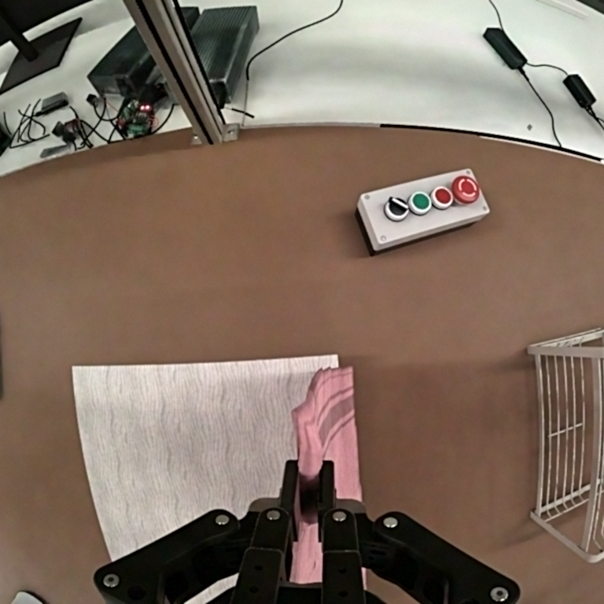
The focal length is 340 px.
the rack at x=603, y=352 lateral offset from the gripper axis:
Right 0.330 m.
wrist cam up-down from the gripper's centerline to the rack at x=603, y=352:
Up 0.007 m.
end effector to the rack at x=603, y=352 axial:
0.158 m.
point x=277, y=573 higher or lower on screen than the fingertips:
Lower.
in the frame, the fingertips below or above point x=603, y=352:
Below.
